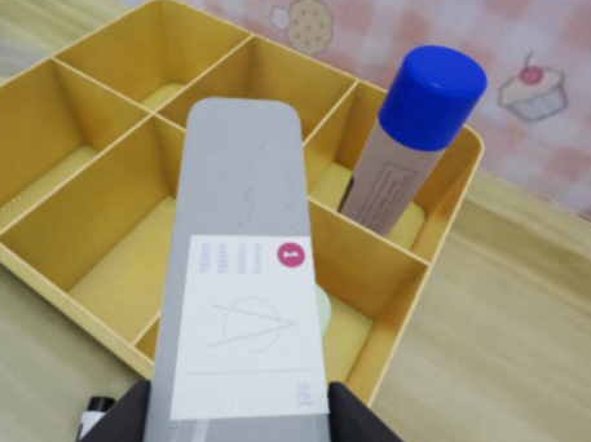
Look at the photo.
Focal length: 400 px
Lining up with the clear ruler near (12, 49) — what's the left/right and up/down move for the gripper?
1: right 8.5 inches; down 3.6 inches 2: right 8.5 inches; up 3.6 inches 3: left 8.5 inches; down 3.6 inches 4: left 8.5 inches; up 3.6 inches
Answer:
4
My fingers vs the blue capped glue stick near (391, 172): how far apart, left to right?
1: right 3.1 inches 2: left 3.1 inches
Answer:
1
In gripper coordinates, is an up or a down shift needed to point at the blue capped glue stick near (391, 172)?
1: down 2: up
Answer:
2
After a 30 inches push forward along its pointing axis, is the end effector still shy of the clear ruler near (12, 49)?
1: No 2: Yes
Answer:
1
